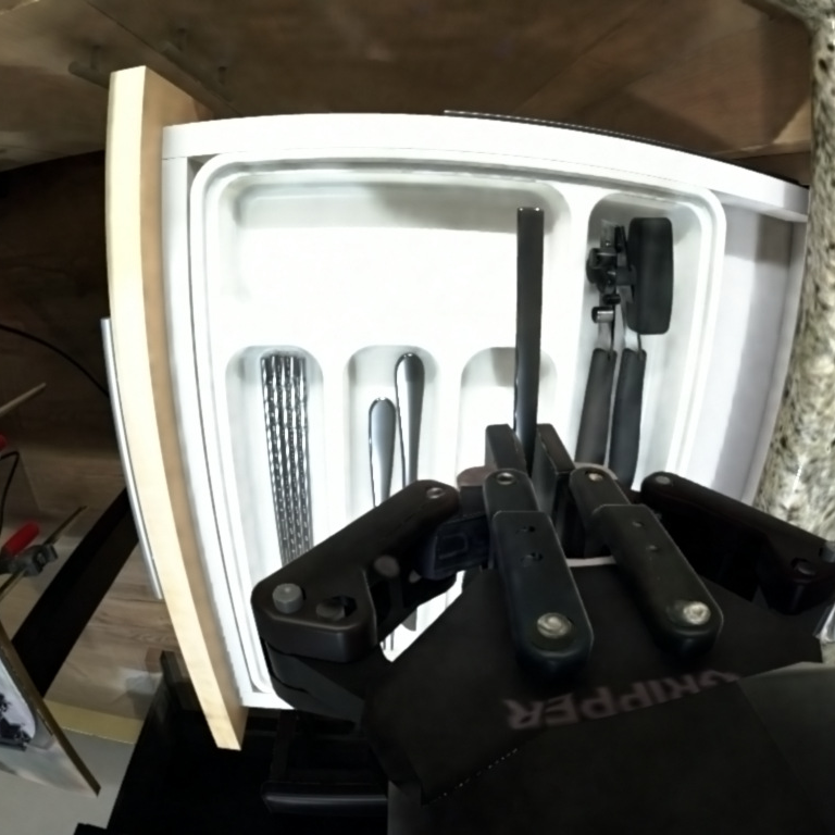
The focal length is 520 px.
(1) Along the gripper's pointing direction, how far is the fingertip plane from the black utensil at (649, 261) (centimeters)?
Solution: Approx. 11.7 cm.
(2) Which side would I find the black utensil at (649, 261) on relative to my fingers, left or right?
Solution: Right.
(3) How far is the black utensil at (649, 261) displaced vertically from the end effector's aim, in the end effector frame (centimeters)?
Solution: 6.0 cm up.
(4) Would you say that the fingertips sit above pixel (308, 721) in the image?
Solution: Yes.
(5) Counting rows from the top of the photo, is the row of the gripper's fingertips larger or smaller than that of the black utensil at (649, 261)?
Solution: Larger.
